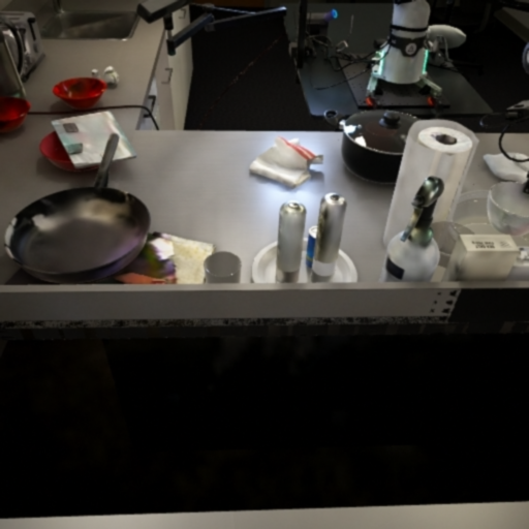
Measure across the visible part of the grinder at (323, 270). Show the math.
Physical span ≈ 4.7 cm
Edge pixels: (312, 269), (334, 272)
Span in pixels = sqrt((334 - 312)^2 + (272 - 269)^2) = 22 px
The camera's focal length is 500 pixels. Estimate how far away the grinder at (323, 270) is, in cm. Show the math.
Distance from the camera = focal length * physical span / span in pixels = 500 * 4.7 / 22 = 106.8 cm
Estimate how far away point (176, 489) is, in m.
1.656
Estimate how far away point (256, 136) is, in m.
1.554
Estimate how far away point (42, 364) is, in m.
2.001
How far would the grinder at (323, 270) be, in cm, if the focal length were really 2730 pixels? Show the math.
Distance from the camera = focal length * physical span / span in pixels = 2730 * 4.7 / 22 = 583.2 cm
